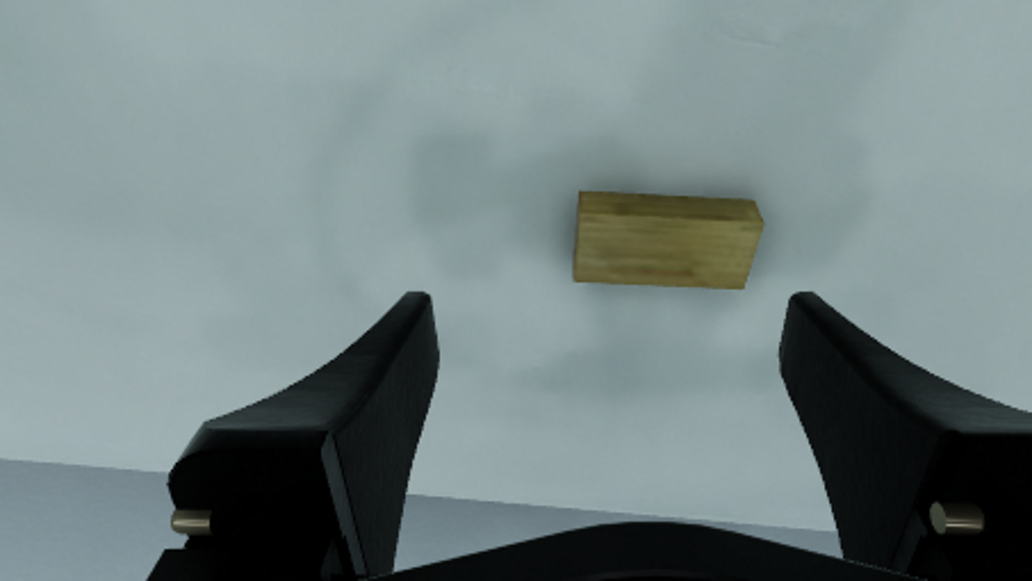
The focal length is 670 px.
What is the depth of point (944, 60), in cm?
19.9
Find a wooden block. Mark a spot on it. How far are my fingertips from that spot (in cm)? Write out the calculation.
Where the fingertips would meet: at (608, 328), depth ≈ 17.2 cm
Wooden block: at (693, 242), depth ≈ 22.2 cm
Ahead = object depth - fingertip depth = 22.2 - 17.2 = 5.0 cm
Right of the fingertips ≈ 3.1 cm
Down from the fingertips ≈ -2.4 cm
Straight-line distance = sqrt(ahead^2 + right^2 + down^2) = sqrt(5.0^2 + 3.1^2 + (-2.4)^2) = 6.4 cm
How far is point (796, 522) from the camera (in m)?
0.363
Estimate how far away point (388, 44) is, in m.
0.193
